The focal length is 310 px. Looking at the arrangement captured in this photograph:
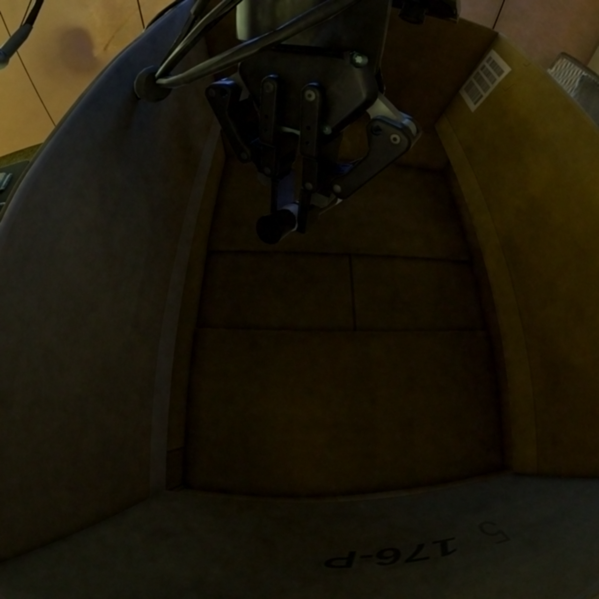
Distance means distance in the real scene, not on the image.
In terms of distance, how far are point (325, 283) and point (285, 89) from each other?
24.3cm

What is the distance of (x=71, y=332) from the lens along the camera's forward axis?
0.390 ft

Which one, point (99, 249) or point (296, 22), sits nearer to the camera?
point (296, 22)

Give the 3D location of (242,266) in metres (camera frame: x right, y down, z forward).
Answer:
(-0.068, -0.039, 0.365)

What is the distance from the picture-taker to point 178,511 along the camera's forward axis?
155 millimetres

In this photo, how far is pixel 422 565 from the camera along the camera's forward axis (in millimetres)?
93

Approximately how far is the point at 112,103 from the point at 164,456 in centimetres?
24.3

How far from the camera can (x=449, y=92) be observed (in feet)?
1.01

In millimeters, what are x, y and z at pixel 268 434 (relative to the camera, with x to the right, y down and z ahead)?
(-30, 133, 287)

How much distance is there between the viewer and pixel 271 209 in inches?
8.29

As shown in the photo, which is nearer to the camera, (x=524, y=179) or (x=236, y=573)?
(x=236, y=573)

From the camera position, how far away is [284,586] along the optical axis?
0.279 ft

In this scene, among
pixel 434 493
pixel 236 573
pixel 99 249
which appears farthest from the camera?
pixel 434 493

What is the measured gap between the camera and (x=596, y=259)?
15.4 cm

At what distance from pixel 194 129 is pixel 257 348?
23.5 centimetres

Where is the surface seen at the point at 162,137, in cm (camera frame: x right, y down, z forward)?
(-10.6, -12.4, 20.1)

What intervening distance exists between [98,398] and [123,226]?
0.10m

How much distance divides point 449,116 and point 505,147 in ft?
0.40

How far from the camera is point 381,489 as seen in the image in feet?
0.87

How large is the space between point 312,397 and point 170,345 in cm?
15.0

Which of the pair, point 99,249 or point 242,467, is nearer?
point 99,249

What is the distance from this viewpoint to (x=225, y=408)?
0.968 ft

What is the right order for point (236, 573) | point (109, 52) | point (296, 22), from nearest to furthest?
point (296, 22) → point (236, 573) → point (109, 52)
